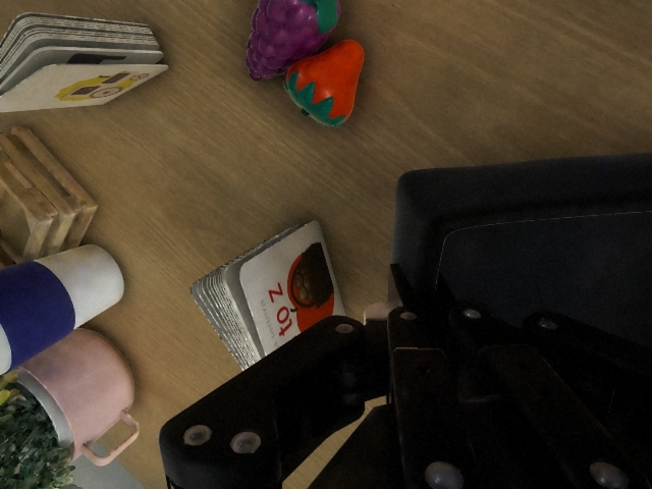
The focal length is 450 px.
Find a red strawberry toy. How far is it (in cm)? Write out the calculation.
Position in the image: (337, 65)
Endpoints: (317, 54), (347, 119)
Size in pixels = √((347 - 317)² + (119 - 54)²) = 72 px
Physical size ≈ 4.1 cm
Depth = focal length · physical size / size in pixels = 450 · 4.1 / 72 = 25.6 cm
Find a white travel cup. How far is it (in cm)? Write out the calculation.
Position in the image: (56, 296)
Endpoints: (22, 261), (68, 335)
Size in pixels = √((68 - 22)² + (335 - 261)²) = 87 px
Physical size ≈ 7.6 cm
Depth = focal length · physical size / size in pixels = 450 · 7.6 / 87 = 39.3 cm
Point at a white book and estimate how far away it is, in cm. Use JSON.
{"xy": [34, 70], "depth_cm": 27.7}
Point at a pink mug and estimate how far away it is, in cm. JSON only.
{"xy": [74, 385], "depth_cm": 43.6}
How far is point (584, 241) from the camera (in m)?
0.192
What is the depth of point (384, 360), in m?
0.119
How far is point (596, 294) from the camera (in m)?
0.201
